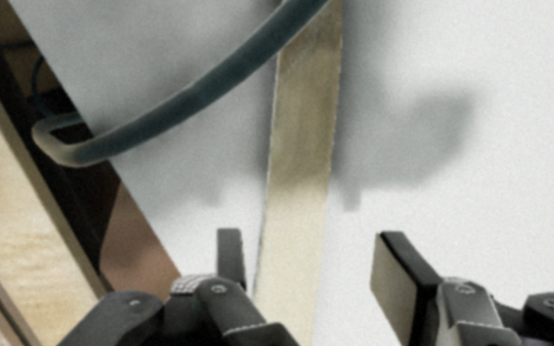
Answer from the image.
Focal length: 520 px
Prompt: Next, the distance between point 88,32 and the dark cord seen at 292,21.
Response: Close to 74mm.

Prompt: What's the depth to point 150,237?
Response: 1248mm, roughly.

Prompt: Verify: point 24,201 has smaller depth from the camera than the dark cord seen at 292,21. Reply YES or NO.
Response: NO

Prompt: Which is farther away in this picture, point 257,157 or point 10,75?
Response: The farther one is point 10,75.

